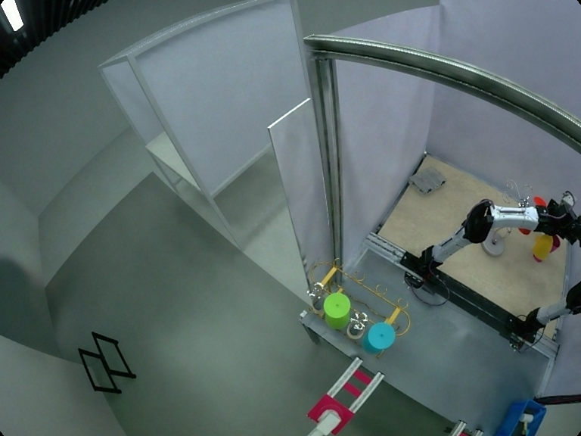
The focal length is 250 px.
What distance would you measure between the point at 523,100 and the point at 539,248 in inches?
36.93

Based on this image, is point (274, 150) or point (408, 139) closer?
point (274, 150)

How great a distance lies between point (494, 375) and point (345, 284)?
2.644ft

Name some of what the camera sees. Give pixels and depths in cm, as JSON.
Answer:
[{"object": "green glass", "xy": [340, 303], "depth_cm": 66.4}, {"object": "yellow wine glass", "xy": [543, 247], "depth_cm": 61.9}, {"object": "gold rack", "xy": [394, 316], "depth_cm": 61.2}, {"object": "silver wine glass rack", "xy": [490, 248], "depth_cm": 92.6}, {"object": "blue glass", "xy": [374, 339], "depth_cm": 58.3}]

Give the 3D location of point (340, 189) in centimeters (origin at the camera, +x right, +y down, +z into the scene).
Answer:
(11.4, -6.5, 55.9)

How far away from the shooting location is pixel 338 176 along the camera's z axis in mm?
532

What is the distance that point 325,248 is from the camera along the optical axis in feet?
2.556

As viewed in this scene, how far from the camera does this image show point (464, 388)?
0.641 meters

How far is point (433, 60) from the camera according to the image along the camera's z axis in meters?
0.208

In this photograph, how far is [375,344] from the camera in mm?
574

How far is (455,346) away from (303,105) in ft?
3.366

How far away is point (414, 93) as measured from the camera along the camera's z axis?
0.826 m

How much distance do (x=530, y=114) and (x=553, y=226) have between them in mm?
672

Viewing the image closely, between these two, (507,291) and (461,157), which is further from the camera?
(461,157)

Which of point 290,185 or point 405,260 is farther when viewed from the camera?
point 405,260

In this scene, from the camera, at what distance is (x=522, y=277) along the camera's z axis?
2.673 ft

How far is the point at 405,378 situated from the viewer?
2.418ft

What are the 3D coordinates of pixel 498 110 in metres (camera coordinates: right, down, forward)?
(1.057, -0.549, 0.865)
